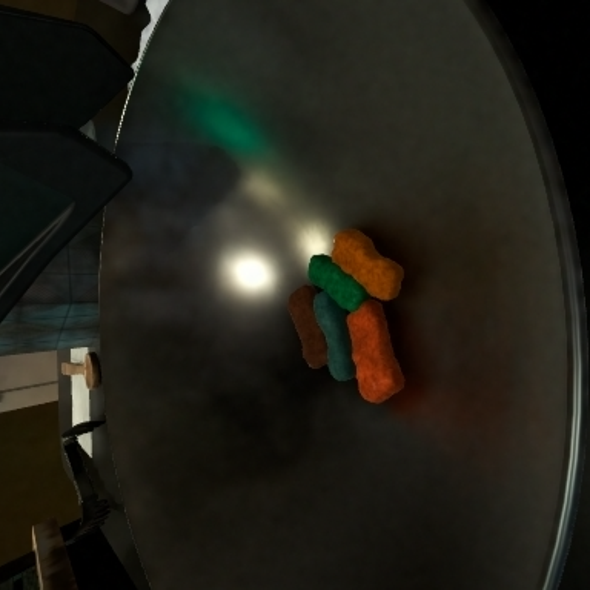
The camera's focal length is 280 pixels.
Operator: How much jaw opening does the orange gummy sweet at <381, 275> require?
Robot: 1.0 centimetres.
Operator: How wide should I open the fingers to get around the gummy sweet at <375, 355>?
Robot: 1.2 centimetres.
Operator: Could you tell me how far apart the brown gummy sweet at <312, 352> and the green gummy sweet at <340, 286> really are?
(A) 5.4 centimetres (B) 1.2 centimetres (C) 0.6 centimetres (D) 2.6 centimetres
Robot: (D)
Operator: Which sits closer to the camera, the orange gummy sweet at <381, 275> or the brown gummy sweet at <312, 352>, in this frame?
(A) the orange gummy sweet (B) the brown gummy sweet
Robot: (A)
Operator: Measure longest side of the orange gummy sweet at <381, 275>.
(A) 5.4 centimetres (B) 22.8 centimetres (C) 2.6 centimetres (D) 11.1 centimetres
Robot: (C)
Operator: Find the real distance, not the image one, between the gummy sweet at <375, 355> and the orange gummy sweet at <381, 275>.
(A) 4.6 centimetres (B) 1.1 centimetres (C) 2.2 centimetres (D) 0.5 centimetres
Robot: (C)
